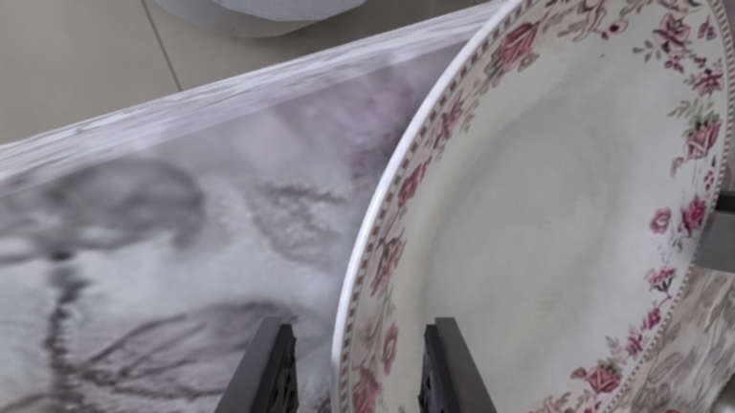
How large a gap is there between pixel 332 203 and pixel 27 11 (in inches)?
30.55

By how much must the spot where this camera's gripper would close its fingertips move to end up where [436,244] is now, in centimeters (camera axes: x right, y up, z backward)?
(2.2, 2.3, -2.7)

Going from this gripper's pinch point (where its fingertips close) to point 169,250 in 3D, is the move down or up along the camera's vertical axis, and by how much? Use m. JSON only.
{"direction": "up", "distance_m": 0.025}

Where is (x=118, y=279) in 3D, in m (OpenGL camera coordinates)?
(-0.050, -0.015, -0.071)

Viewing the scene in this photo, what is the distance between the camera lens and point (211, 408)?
0.090m

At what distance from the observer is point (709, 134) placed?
136 mm

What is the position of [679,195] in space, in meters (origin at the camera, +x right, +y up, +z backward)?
(0.132, 0.005, -0.149)

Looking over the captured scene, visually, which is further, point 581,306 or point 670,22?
point 581,306

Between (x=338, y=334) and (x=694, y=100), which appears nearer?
(x=338, y=334)

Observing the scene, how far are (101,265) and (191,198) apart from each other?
0.067 ft

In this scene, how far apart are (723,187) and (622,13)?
0.228 m

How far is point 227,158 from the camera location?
0.074 meters

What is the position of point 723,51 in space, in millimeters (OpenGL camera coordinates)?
(116, 51, -115)

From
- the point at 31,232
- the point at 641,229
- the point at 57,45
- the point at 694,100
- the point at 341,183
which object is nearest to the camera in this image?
the point at 31,232

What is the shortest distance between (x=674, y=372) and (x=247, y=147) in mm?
409

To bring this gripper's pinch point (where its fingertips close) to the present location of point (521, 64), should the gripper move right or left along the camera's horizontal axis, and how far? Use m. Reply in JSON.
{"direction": "right", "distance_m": 0.037}

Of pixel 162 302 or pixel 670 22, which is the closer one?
pixel 162 302

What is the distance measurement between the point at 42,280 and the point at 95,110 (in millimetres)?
744

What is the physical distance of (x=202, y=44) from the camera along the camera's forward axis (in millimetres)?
692

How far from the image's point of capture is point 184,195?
7.2 centimetres

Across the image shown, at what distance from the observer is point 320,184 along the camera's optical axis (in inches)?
3.42

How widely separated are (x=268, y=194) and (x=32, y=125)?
77.0 centimetres

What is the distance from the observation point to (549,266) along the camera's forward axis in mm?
142

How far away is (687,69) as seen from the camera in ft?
0.385

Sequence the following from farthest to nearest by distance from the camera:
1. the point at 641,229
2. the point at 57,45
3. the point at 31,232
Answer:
the point at 57,45 > the point at 641,229 > the point at 31,232

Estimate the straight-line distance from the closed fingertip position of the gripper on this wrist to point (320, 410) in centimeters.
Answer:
4.5

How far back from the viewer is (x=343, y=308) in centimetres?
6.5
